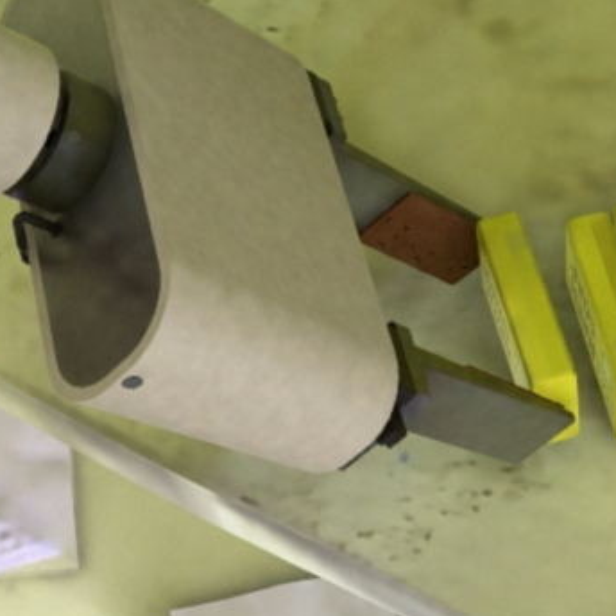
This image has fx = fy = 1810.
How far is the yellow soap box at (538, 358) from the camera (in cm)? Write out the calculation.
True size ≈ 7.7 cm
Endpoints: (491, 216), (565, 438)
Size in pixels = √((565 − 491)² + (438 − 216)²) = 234 px
Depth = focal length × true size / size in pixels = 1810 × 7.7 / 234 = 59.6 cm
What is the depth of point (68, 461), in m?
1.133
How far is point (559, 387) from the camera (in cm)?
56.2
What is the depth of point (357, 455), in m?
0.508
